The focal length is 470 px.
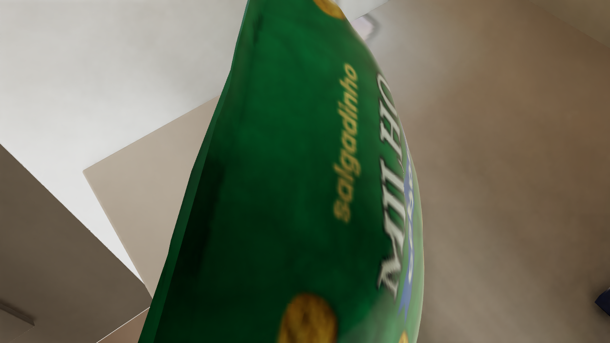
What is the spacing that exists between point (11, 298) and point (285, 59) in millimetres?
529

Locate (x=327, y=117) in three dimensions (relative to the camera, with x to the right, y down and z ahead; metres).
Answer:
(0.007, -0.015, 0.135)

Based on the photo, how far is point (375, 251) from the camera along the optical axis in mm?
127

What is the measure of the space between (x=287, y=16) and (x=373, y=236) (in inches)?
2.89

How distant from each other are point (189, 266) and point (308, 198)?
1.46 inches

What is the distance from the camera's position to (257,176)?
11.0cm

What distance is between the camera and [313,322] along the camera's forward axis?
0.106 m

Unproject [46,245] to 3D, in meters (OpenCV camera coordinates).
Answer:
(-0.275, 0.078, 0.497)

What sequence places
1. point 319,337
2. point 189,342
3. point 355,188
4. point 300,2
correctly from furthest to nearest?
point 300,2
point 355,188
point 319,337
point 189,342

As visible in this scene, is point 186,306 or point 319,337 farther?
point 319,337

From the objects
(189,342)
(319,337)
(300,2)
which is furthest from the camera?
(300,2)

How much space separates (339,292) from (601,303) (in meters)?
0.221

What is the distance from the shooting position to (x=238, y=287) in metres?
0.094

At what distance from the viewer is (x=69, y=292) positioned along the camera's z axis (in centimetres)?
57.6

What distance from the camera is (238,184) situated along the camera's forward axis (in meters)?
0.106

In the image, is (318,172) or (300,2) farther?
(300,2)

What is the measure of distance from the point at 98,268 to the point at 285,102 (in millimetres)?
535

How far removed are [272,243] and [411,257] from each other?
7.5 centimetres

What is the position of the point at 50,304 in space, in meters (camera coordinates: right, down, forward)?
(-0.310, 0.162, 0.568)

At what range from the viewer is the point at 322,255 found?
0.370ft

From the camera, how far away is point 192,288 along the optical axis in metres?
0.088

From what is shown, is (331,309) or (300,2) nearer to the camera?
(331,309)

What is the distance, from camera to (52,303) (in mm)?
569
